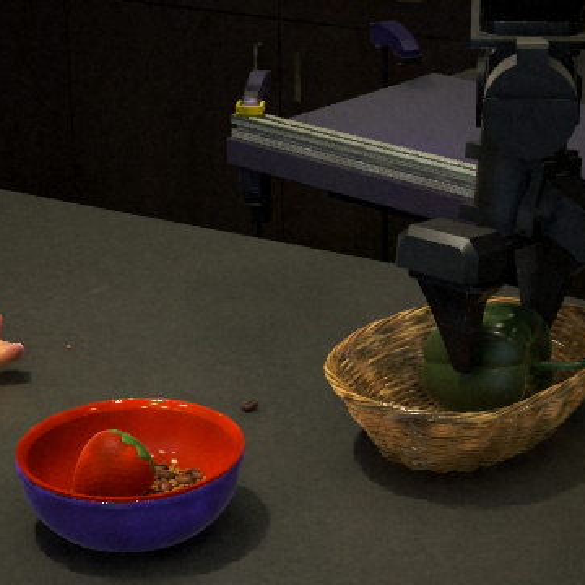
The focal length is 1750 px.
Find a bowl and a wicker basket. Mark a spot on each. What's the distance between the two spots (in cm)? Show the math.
Bowl: at (122, 527), depth ~ 100.0 cm
Wicker basket: at (439, 452), depth ~ 109.5 cm
Offset across the image ~ 18.7 cm
Depth offset = 109.5 - 100.0 = 9.5 cm
Total distance = sqrt(offset across the image**2 + depth offset**2) = sqrt(18.7**2 + 9.5**2) = 21.0 cm
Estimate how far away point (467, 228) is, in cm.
110.1
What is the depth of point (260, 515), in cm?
107.5
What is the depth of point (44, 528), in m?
1.059
